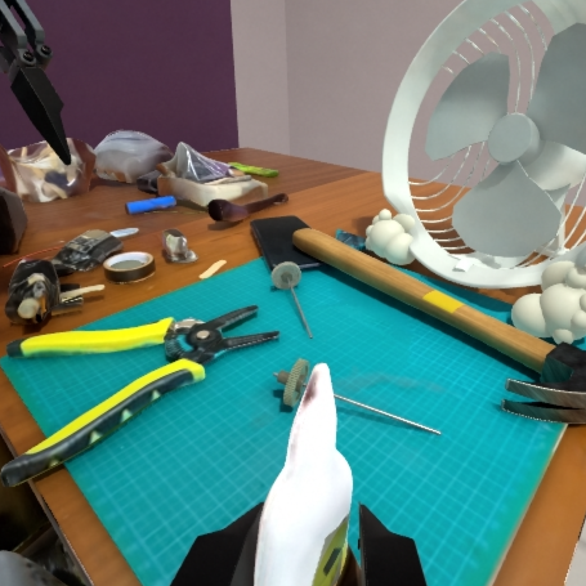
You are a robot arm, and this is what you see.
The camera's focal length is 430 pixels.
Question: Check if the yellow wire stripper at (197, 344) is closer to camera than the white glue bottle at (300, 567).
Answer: no

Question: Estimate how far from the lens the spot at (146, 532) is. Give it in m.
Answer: The spot at (146, 532) sits about 0.200 metres away.

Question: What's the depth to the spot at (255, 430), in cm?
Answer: The depth is 24.5 centimetres.

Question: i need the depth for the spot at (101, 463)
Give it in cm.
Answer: 23.4 centimetres.

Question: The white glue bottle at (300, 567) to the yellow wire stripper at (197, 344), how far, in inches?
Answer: About 7.8 inches.

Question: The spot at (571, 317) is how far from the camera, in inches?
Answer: 11.0 inches, roughly.

